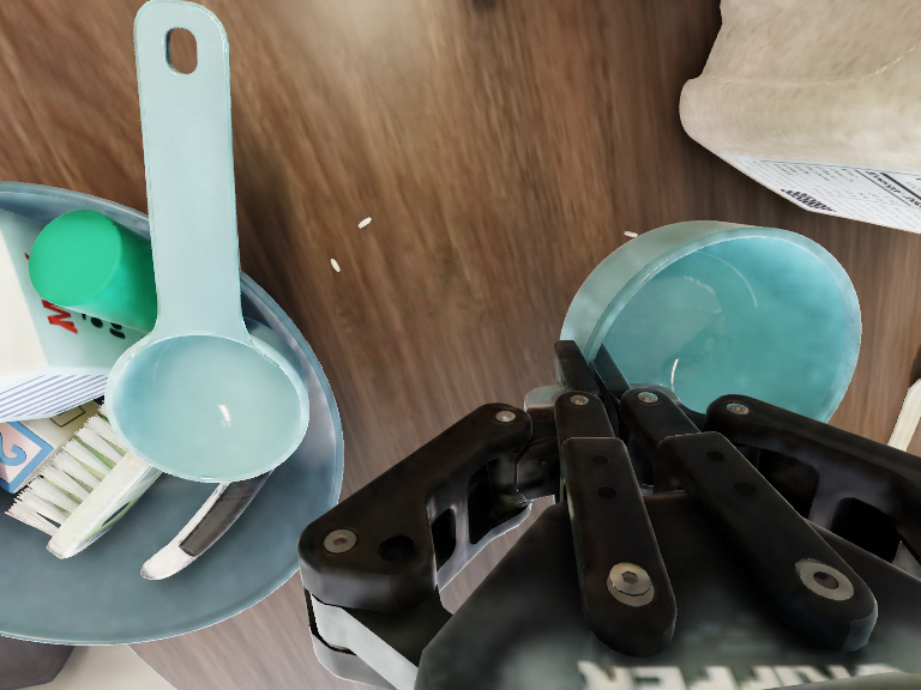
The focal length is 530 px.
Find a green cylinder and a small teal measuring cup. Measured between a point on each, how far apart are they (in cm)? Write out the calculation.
Green cylinder: pixel (70, 265), depth ≈ 15.2 cm
Small teal measuring cup: pixel (214, 401), depth ≈ 20.4 cm
Offset in the image plane ≈ 4.8 cm
Depth offset = 20.4 − 15.2 = 5.2 cm
Straight-line distance = √(offset in the image plane² + depth offset²) = √(4.8² + 5.2²) = 7.1 cm
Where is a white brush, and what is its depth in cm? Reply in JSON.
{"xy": [98, 483], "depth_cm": 20.4}
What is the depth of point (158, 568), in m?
0.21
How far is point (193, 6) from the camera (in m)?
0.13
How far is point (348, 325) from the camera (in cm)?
23.9
